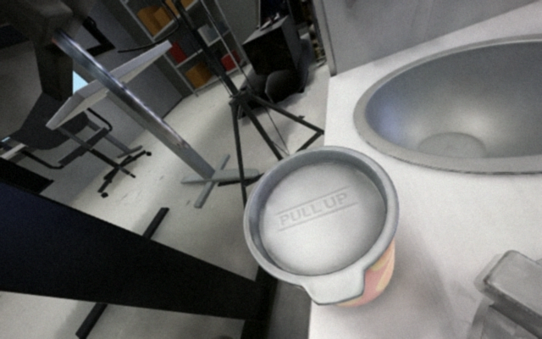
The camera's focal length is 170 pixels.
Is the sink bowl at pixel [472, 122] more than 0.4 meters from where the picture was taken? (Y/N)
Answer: N
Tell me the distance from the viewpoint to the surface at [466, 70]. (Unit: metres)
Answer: 0.177
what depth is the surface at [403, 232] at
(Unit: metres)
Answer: 0.101
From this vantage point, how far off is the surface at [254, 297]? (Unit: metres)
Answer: 0.438
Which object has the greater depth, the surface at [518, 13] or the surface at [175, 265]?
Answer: surface at [175, 265]
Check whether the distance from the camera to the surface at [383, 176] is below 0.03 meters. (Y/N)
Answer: N
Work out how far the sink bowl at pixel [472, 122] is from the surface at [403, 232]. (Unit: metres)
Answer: 0.177
